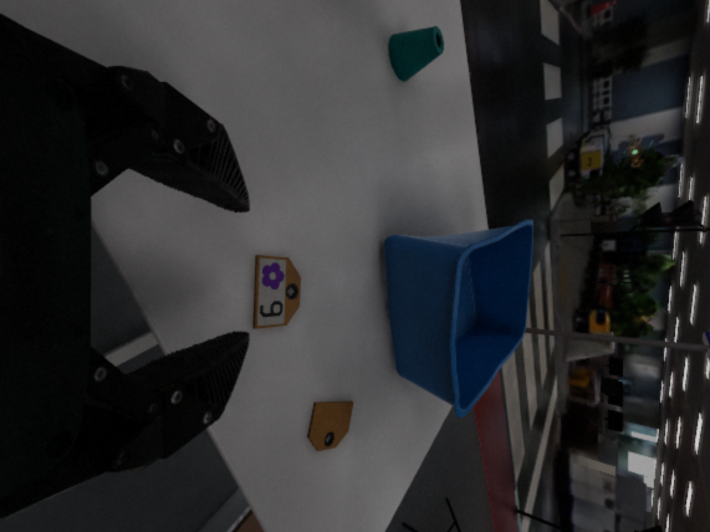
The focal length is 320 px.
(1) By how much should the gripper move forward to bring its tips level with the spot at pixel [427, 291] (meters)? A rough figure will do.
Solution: 0.13 m.
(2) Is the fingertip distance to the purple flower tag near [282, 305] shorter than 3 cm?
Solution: Nope.
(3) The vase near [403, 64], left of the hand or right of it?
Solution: Right.
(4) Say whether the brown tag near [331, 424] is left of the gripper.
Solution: Nope.
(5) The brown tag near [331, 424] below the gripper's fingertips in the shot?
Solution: Yep.
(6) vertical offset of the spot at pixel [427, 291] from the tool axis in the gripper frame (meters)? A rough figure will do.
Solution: 0.02 m down.
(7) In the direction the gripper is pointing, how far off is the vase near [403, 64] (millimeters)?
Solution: 183 mm.
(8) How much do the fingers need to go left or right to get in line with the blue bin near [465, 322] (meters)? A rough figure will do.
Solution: 0.20 m to the right.
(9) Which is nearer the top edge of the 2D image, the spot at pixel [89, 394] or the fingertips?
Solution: The fingertips.
